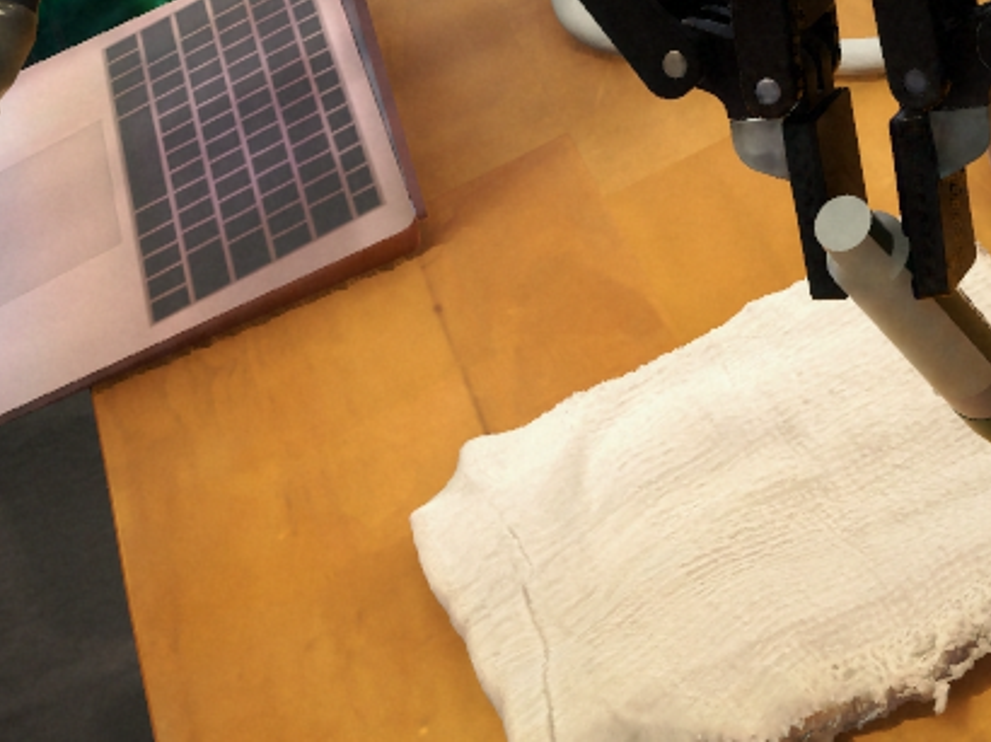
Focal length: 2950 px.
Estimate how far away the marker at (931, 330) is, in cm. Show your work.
Real size ≈ 1.7 cm
Opposite edges: (904, 355), (968, 297)
Size in pixels = sqrt((968 - 904)^2 + (355 - 297)^2) = 86 px
Depth = focal length * real size / size in pixels = 2950 * 1.7 / 86 = 58.3 cm
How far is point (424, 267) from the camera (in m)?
1.176
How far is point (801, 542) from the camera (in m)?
0.920
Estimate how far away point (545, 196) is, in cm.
118.5
